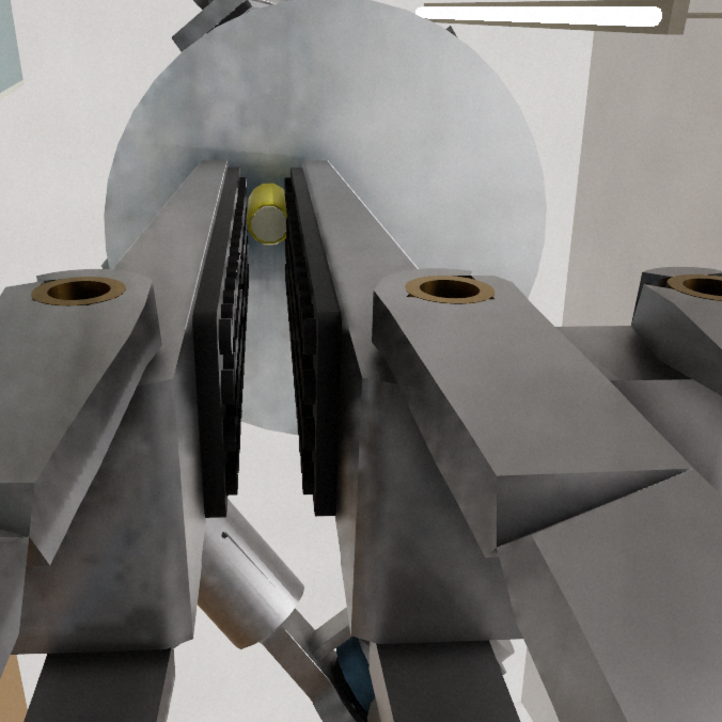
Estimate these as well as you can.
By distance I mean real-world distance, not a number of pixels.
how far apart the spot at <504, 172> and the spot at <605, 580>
About 12.0 cm.
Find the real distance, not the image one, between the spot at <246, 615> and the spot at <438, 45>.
About 51.6 cm.
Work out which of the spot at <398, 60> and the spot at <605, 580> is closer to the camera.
The spot at <605, 580>.
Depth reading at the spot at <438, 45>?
About 12.7 cm.
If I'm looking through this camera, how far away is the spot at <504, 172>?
About 13.7 cm.
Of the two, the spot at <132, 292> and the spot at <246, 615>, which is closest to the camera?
The spot at <132, 292>.
